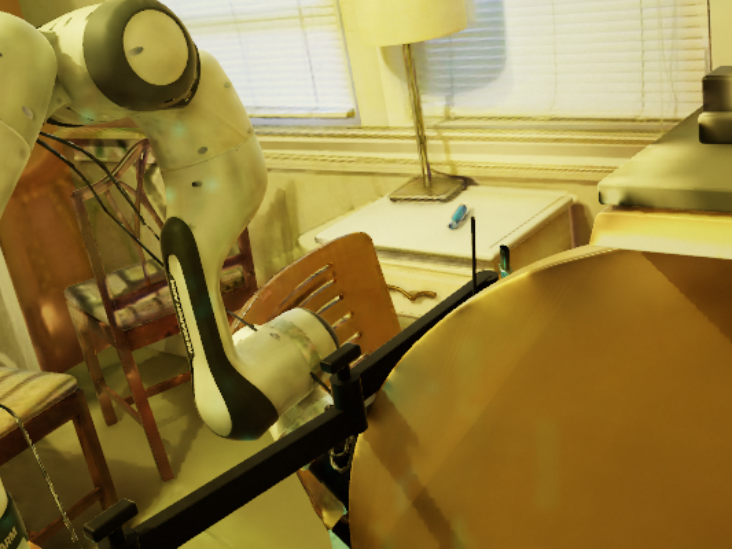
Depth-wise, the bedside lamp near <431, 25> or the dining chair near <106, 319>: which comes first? The bedside lamp
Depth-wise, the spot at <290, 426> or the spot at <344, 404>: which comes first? The spot at <344, 404>
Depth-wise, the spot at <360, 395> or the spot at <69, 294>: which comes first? The spot at <360, 395>
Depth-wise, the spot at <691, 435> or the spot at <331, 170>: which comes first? The spot at <691, 435>
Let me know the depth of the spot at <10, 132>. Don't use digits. Thirty-one inches
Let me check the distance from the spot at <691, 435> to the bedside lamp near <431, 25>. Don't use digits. Fifty-six inches
